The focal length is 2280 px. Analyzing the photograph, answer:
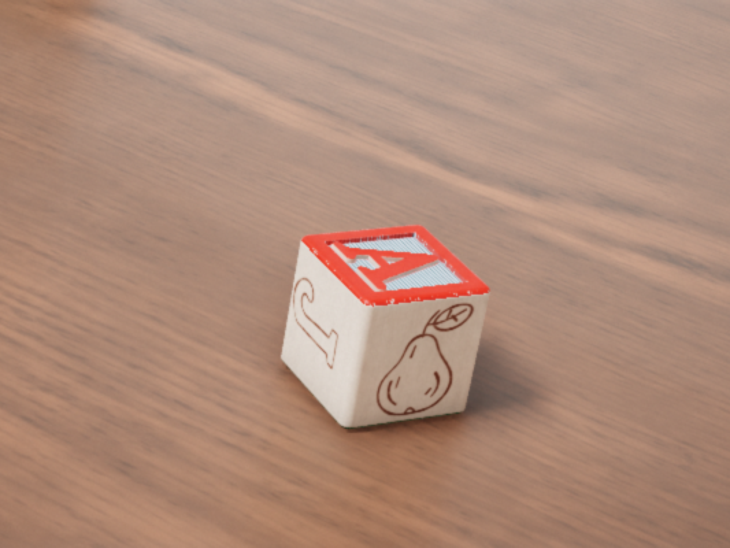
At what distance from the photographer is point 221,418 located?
0.47m

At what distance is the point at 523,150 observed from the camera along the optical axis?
24.28 inches

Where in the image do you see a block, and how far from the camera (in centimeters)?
(366,352), 46.3 centimeters

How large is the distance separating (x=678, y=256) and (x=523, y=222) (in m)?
0.04

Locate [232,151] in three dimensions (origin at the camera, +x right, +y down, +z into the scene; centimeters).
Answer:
(-3.4, -3.1, 58.5)

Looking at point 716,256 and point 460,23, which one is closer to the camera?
point 716,256

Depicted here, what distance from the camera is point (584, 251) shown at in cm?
56.6

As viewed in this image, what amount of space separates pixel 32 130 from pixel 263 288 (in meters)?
0.09

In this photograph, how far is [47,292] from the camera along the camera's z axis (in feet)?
1.65

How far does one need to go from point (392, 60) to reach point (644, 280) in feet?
0.44

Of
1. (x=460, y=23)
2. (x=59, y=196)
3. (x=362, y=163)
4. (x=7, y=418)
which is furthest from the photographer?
(x=460, y=23)

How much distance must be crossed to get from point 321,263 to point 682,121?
21.2 centimetres

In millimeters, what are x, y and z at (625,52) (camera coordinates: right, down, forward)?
(79, -67, 696)

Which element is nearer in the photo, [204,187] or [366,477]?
[366,477]

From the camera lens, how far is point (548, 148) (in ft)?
2.04

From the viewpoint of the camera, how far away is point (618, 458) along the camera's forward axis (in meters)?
0.48

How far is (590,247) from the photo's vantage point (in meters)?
0.57

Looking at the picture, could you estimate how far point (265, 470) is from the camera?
0.45 metres
